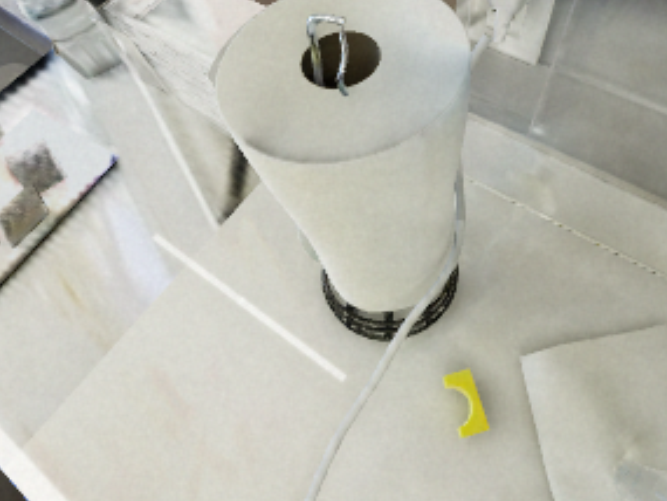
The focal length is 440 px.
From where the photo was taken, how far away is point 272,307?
552 mm

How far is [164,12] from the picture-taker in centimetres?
52.5

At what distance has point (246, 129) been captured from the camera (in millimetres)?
240

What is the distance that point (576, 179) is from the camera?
442 mm

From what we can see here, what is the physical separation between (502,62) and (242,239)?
383 mm

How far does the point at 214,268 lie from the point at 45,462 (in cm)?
27.2

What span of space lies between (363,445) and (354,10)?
0.41 metres

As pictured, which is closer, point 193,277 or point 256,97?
point 256,97

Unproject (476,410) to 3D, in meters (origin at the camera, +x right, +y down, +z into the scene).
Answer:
(0.148, 0.161, 0.427)

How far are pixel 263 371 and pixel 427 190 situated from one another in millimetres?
338

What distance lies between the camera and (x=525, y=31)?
349 mm

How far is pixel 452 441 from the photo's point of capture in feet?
1.48

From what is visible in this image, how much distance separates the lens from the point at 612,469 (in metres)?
0.40

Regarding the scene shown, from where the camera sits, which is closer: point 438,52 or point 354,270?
point 438,52

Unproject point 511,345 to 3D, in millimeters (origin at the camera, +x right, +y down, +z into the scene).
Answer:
(206, 107, 474)

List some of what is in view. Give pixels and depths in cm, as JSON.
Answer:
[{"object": "power cable", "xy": [361, 399], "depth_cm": 39.5}]

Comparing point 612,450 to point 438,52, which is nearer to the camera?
point 438,52

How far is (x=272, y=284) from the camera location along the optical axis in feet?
1.85
